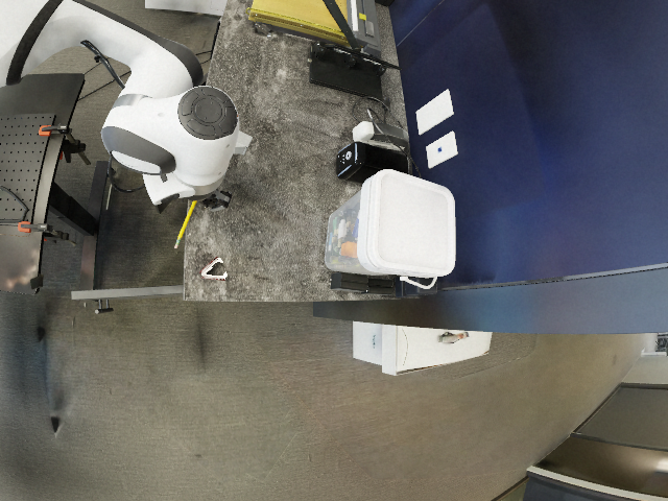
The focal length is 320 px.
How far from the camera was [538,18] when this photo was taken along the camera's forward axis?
489mm

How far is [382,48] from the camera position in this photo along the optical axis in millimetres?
978

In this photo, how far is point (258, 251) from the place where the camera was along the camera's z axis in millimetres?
706

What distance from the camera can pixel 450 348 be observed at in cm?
145.8

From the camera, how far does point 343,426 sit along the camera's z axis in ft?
5.260

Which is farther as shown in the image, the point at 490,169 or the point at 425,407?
the point at 425,407

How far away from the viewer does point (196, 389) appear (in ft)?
4.353

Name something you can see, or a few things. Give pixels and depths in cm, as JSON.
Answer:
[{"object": "small black blocks", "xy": [344, 279], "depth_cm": 72.0}, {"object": "black hole punch", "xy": [329, 63], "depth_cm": 84.6}]

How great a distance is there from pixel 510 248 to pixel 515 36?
0.506m

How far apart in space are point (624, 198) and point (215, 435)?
172.6 centimetres

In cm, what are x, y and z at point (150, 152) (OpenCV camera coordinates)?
(-21.1, -11.3, 32.0)

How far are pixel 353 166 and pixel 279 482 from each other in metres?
1.614

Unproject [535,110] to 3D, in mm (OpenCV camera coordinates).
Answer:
(422, -294, 540)

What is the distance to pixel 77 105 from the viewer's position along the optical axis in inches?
47.90

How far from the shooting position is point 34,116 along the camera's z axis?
54.0 centimetres

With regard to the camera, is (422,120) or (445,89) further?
(422,120)

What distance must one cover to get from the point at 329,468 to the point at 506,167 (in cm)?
171.3

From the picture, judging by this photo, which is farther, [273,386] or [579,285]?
[273,386]
